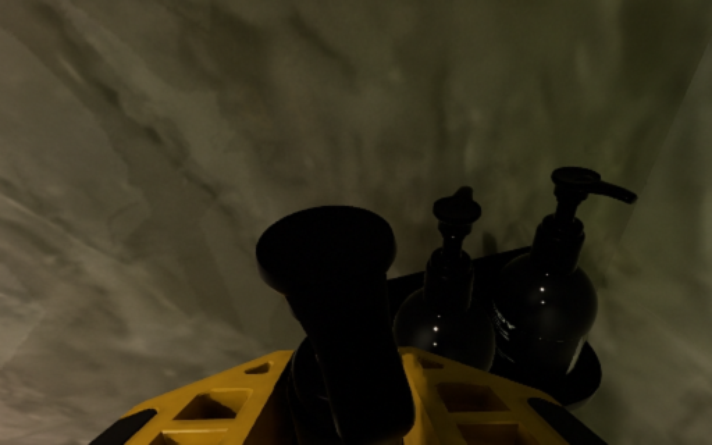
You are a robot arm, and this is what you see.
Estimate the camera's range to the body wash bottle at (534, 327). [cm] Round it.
21 cm

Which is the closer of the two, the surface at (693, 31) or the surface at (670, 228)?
the surface at (693, 31)

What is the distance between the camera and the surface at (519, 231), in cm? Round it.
26 cm

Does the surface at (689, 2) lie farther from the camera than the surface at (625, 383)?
no

